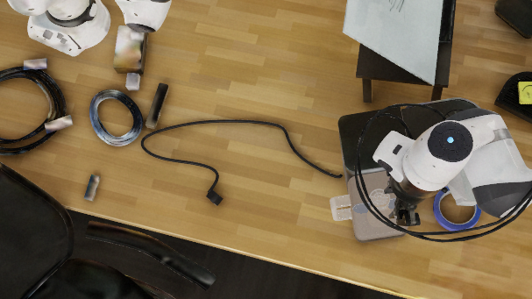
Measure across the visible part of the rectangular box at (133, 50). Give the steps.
Actual size: about 7.7 cm
Edges: (115, 48), (146, 52)
Size in pixels = sqrt((146 - 115)^2 + (52 - 48)^2) = 31 px
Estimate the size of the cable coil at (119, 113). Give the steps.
Actual size: about 12.1 cm
Edges: (95, 132), (134, 102)
Size in pixels = sqrt((134 - 95)^2 + (132 - 102)^2) = 49 px
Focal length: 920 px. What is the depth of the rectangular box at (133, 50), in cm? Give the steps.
Depth = focal length * actual size / size in pixels = 920 * 7.7 / 31 = 228.5 cm
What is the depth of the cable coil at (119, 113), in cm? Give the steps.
Depth = focal length * actual size / size in pixels = 920 * 12.1 / 49 = 227.2 cm
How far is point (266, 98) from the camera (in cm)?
225.0
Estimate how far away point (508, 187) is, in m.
1.489
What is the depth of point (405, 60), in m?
1.928
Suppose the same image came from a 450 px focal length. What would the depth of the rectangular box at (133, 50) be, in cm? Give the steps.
Depth = focal length * actual size / size in pixels = 450 * 7.7 / 31 = 111.8 cm
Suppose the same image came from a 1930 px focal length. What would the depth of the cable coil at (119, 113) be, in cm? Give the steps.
Depth = focal length * actual size / size in pixels = 1930 * 12.1 / 49 = 476.6 cm
